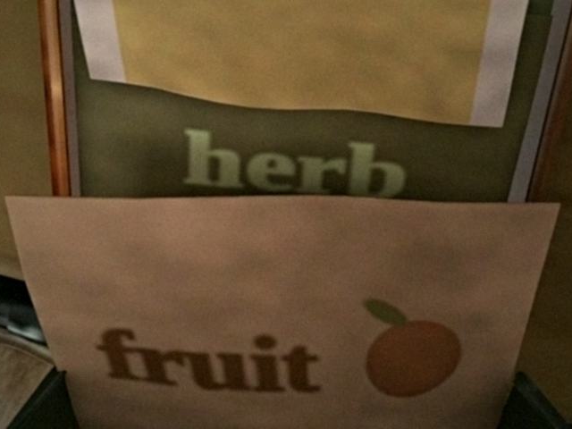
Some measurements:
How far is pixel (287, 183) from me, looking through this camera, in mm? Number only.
89

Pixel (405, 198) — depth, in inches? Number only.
3.5

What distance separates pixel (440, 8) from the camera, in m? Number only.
0.073

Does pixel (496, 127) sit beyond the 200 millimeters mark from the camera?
No.

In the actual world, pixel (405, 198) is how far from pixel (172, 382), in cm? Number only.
4.5

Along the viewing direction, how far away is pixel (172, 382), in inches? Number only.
3.1

